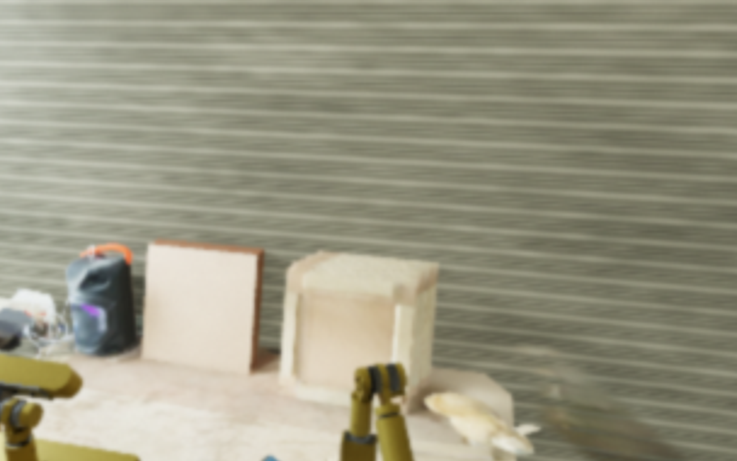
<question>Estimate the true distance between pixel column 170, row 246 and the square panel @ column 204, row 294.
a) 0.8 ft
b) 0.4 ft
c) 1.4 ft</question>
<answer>a)</answer>
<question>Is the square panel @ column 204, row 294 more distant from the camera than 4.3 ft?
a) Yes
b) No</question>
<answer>a)</answer>
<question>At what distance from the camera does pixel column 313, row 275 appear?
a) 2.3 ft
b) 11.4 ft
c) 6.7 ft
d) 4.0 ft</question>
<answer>c)</answer>
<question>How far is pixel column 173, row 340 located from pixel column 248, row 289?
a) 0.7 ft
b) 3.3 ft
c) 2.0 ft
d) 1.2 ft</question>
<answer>d)</answer>
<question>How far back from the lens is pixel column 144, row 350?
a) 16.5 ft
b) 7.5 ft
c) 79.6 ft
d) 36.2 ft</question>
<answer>b)</answer>
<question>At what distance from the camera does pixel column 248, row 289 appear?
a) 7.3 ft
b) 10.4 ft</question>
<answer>a)</answer>
